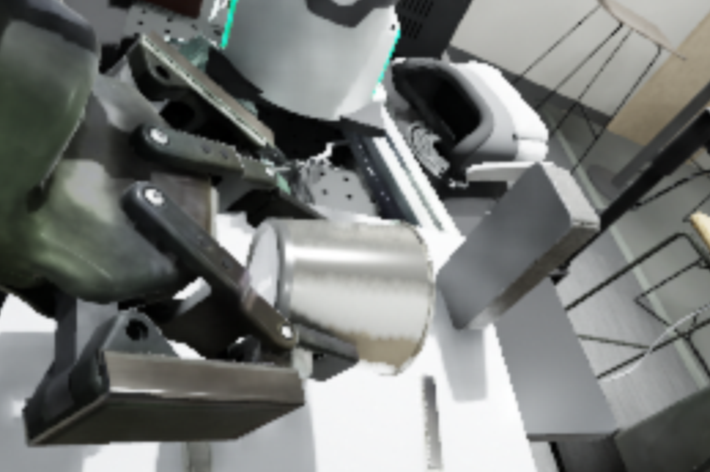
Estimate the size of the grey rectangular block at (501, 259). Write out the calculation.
Real size ~ 12.8 cm
Endpoints: (449, 312), (578, 184)
Size in the image = sqrt((578 - 449)**2 + (312 - 184)**2) = 182 px
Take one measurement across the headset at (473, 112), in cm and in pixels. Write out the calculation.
Real size ~ 11.3 cm
Endpoints: (439, 137), (512, 86)
Size in the image = sqrt((512 - 439)**2 + (137 - 86)**2) = 89 px
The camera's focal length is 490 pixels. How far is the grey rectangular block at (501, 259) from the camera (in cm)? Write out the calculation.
Distance from the camera = focal length * real size / size in the image = 490 * 12.8 / 182 = 34.5 cm
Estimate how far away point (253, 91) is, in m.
0.430
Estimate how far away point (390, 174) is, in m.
0.465
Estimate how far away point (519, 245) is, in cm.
30.5
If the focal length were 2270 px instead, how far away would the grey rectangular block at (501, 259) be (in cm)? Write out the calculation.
Distance from the camera = focal length * real size / size in the image = 2270 * 12.8 / 182 = 159.6 cm
